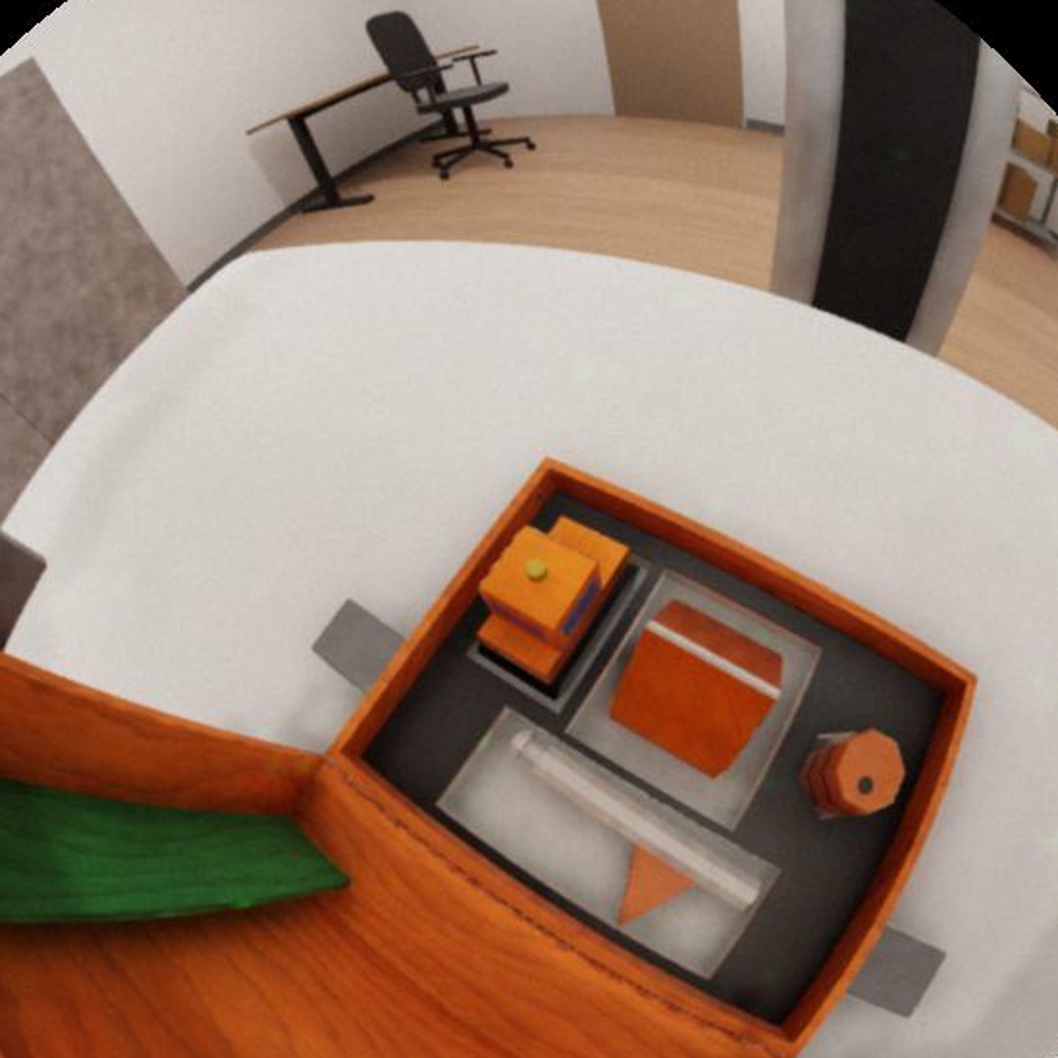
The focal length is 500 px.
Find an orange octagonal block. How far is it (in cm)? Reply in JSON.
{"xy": [839, 791], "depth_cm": 7.1}
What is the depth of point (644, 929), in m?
0.085
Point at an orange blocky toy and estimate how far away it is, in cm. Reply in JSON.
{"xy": [563, 596], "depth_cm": 9.2}
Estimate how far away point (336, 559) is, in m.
0.149
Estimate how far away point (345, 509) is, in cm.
15.7
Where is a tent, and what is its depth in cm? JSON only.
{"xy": [729, 675], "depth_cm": 8.2}
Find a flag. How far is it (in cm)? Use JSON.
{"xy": [665, 854], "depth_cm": 8.6}
